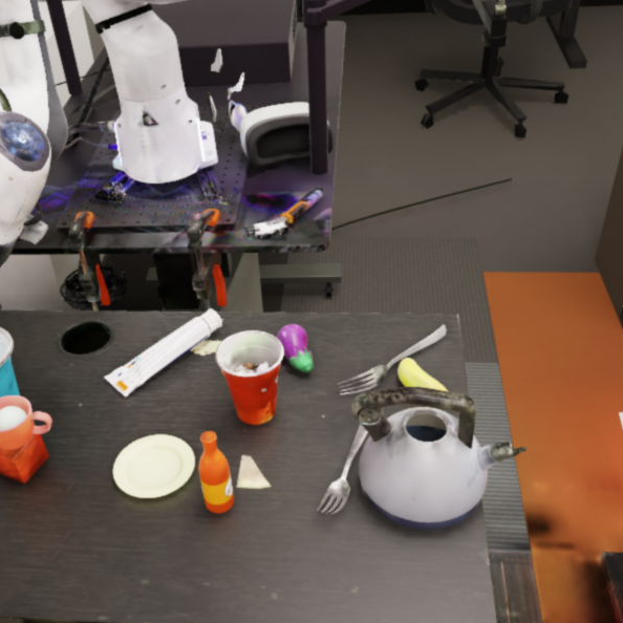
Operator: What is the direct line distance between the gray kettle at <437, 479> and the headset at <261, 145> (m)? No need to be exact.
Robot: 0.8 metres
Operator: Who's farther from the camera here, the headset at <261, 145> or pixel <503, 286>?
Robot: pixel <503, 286>
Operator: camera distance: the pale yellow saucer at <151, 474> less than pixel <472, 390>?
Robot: yes
